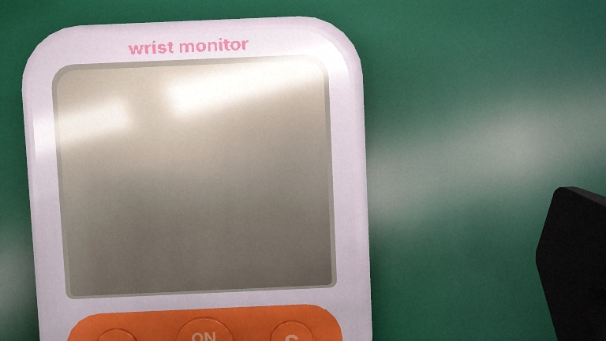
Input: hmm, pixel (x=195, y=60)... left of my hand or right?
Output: Should be left.
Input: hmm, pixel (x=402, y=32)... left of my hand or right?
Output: Should be right.
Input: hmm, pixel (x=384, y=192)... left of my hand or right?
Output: Should be right.
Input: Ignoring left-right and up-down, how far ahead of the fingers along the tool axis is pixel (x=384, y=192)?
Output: 5 cm along the approach axis.
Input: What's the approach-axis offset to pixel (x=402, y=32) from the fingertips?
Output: Around 7 cm forward.
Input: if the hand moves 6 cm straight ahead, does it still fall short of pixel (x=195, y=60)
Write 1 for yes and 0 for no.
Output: 0
